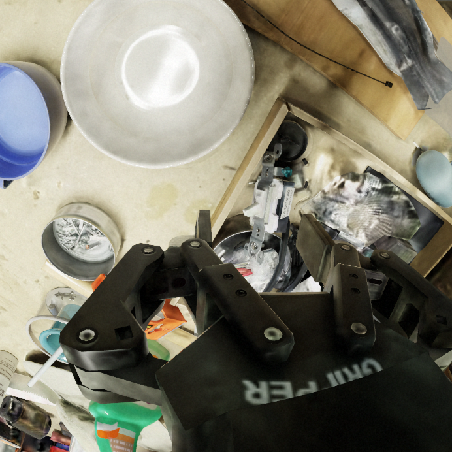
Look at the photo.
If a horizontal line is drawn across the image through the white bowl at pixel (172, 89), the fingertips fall below it.
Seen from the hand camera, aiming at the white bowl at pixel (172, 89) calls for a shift up.
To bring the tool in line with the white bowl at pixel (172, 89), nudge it left.
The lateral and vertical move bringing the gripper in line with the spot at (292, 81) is 50 mm right and 85 mm up.
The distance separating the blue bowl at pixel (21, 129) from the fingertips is 244 mm.
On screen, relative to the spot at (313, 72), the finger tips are lower.
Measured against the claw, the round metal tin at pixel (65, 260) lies left.
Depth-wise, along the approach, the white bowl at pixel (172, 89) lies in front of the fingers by 112 mm.
